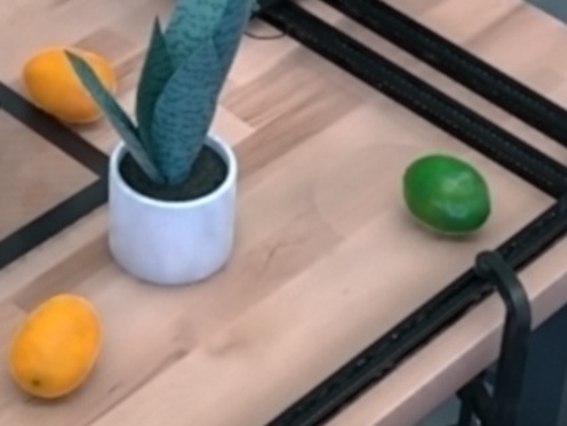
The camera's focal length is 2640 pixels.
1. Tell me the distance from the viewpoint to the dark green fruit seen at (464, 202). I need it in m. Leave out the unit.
1.99
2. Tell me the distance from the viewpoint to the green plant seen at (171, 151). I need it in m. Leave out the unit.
1.90
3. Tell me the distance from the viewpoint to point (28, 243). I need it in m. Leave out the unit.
1.98
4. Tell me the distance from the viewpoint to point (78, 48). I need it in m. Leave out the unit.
2.16
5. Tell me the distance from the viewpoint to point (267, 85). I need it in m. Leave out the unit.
2.14
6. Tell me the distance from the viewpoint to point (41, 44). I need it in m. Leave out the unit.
2.16
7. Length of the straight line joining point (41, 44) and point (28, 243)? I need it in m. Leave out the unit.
0.24
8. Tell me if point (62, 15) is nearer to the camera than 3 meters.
yes
